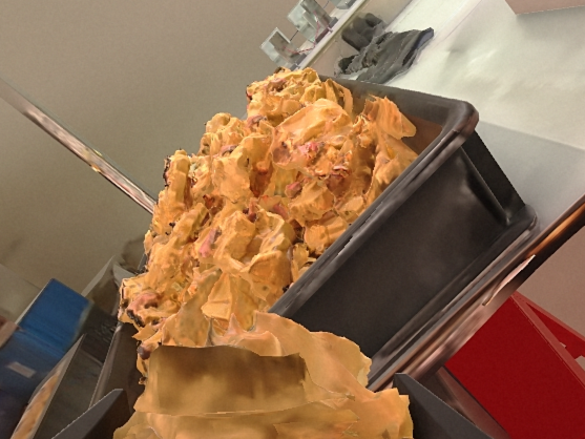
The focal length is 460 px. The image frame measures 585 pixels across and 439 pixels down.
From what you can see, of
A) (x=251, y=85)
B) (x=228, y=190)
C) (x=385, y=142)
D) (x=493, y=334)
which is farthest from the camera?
(x=251, y=85)

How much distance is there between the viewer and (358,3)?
92.3 centimetres

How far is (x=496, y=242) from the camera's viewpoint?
0.997 ft

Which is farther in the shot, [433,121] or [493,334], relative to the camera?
[493,334]

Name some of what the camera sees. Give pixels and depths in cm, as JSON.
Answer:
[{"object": "grey glove", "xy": [398, 56], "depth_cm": 70.3}, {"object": "golden-orange lumpy chunk", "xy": [251, 236], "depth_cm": 43.7}]

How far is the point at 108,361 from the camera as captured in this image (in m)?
0.51

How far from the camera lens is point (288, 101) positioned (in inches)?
19.90

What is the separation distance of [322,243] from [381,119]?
13.5 cm

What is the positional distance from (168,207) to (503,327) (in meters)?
0.50

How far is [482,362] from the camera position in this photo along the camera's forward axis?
2.134 ft

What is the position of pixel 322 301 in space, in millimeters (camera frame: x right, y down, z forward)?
(20, 53, 296)

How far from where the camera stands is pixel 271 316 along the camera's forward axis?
3.65 inches

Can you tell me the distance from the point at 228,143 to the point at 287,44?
1.824ft

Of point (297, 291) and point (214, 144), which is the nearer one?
point (297, 291)

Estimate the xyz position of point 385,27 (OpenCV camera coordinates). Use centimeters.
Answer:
(18.5, -38.0, 90.8)

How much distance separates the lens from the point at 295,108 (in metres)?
0.50

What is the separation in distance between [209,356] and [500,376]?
0.64m

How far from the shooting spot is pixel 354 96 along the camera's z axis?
1.483 ft
